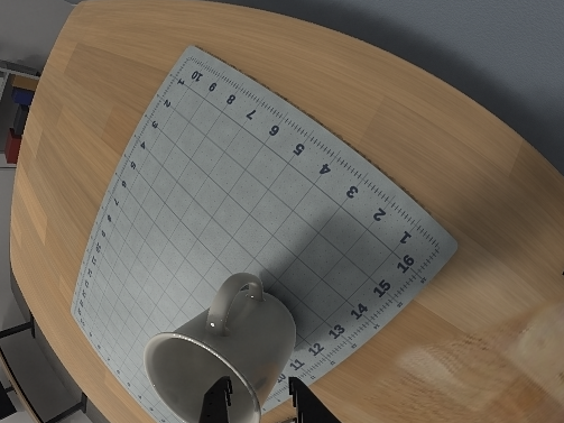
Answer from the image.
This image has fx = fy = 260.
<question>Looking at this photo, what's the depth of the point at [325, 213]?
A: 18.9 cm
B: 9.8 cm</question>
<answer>A: 18.9 cm</answer>
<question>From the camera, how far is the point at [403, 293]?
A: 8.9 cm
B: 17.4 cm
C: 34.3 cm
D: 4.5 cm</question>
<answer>B: 17.4 cm</answer>
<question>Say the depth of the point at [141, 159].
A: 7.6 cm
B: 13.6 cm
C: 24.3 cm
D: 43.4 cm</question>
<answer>C: 24.3 cm</answer>
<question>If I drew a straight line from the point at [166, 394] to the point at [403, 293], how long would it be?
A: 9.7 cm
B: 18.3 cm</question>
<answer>B: 18.3 cm</answer>
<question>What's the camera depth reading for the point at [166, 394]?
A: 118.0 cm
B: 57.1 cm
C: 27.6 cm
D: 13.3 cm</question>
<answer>D: 13.3 cm</answer>
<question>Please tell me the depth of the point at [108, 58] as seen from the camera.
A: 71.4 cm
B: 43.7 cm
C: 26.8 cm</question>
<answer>C: 26.8 cm</answer>
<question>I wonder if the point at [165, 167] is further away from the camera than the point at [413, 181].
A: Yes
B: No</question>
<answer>A: Yes</answer>
